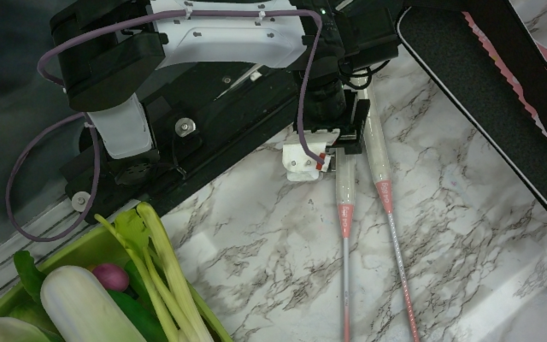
Is the distance from the camera to the point at <158, 19> greater than the distance to the point at <485, 70>? Nope
Find the depth of the celery at <181, 304>. Give it in m. Leave out the unit. 1.074
Looking at this photo, what's the depth of the point at <56, 277> (m)? Leave out the unit. 1.053
What's the camera's distance to the point at <285, 272> (m)? Leave out the unit. 1.187
Let me know the depth of the point at <267, 200>. Give it in m. Leave out the unit. 1.216
